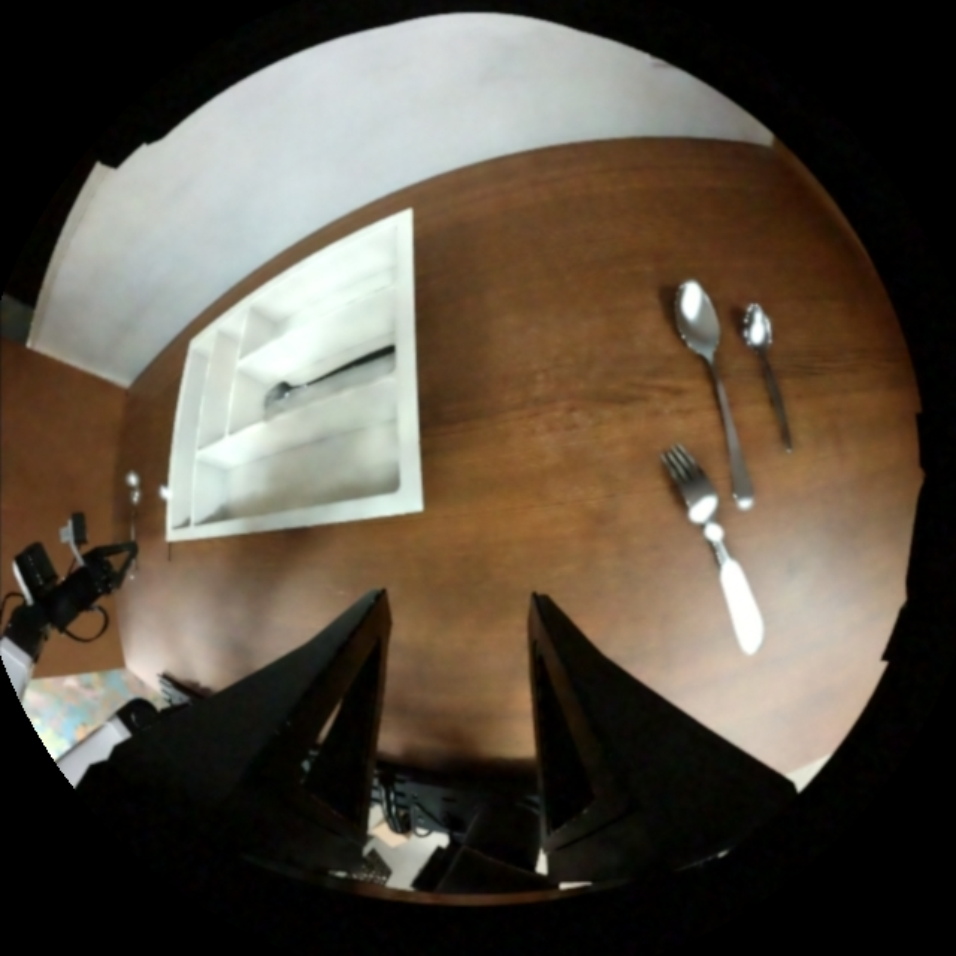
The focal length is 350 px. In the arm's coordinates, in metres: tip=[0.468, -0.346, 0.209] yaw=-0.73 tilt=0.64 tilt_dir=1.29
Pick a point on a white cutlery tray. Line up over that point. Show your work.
White cutlery tray: pixel (354, 462)
Going straight down, the gripper lands at: (538, 560)
Error right in the image ≈ -0.174 m
Error up in the image ≈ 0.087 m
Image right, in the arm's axes = (cos(yaw), sin(yaw)) = (cos(-0.73), sin(-0.73)) = (0.745, -0.667)
Image up, in the arm's axes = (-sin(yaw), cos(yaw)) = (0.667, 0.745)
Move = error right × image right + error up × image up = -0.174 × (0.745, -0.667) + 0.087 × (0.667, 0.745) = (-0.072, 0.181) m
New position = tip + move = (0.468, -0.346) + (-0.072, 0.181) = (0.396, -0.165) m
Length of the move = √((-0.072)² + 0.181²) = 0.195 m
Already lined up (within 0.02 m)? 0.195 ≥ 0.02, so no
